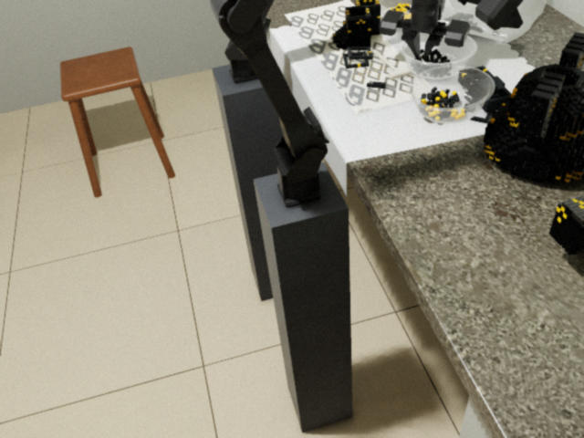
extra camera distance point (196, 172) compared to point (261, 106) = 1.0m
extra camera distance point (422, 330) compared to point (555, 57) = 0.4m
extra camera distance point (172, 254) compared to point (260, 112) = 0.6m
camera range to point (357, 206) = 2.1m
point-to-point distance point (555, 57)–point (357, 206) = 0.9m
